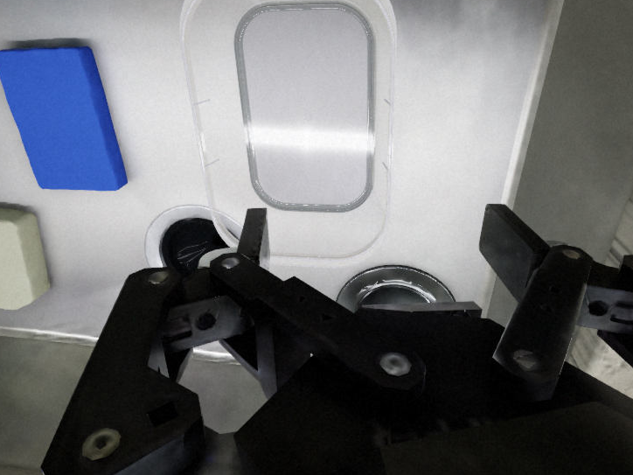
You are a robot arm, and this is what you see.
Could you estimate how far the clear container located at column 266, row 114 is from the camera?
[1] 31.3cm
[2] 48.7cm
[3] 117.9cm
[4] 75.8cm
1
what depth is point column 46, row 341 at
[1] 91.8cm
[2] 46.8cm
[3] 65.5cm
2
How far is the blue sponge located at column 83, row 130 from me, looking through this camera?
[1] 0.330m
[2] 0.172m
1
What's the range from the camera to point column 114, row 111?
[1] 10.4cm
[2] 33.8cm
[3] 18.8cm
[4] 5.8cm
2
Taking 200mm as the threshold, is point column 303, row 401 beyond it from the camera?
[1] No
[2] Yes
1
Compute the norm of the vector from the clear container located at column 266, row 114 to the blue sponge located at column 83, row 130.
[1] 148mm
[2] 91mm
1
